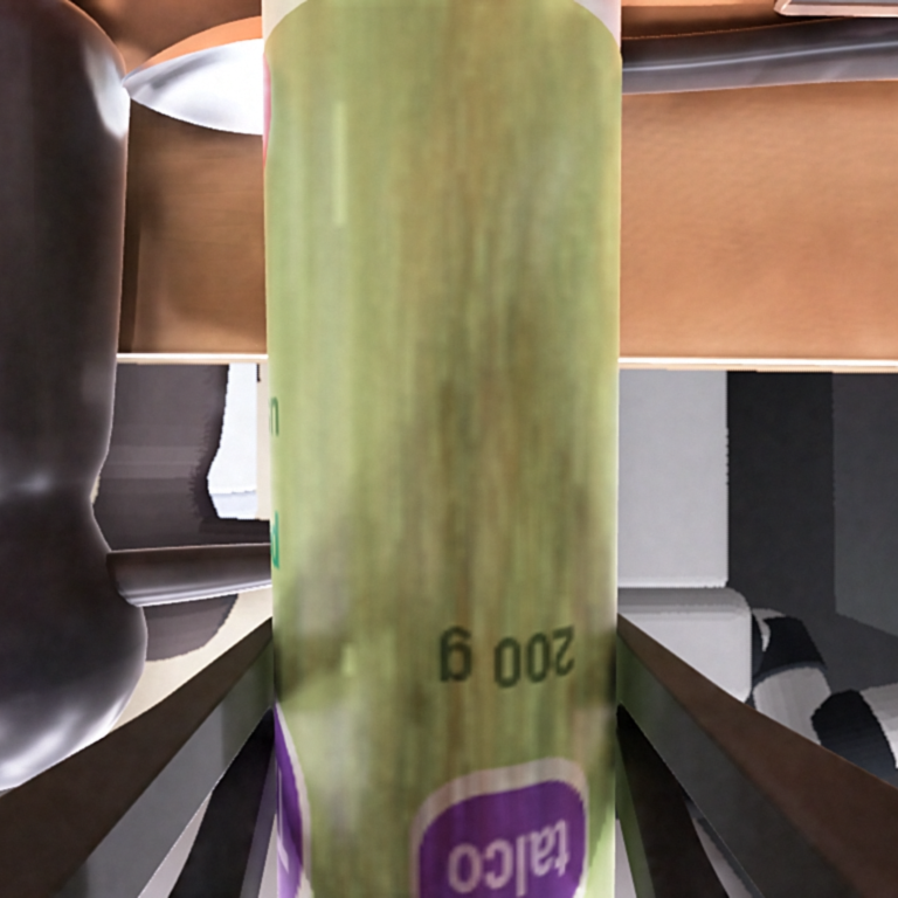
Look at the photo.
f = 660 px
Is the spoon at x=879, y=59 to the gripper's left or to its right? right
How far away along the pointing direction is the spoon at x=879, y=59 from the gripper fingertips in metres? 0.064
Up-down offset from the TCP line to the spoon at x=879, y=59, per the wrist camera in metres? 0.092 up
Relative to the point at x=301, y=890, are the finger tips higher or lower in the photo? higher
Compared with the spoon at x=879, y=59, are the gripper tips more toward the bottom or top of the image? bottom
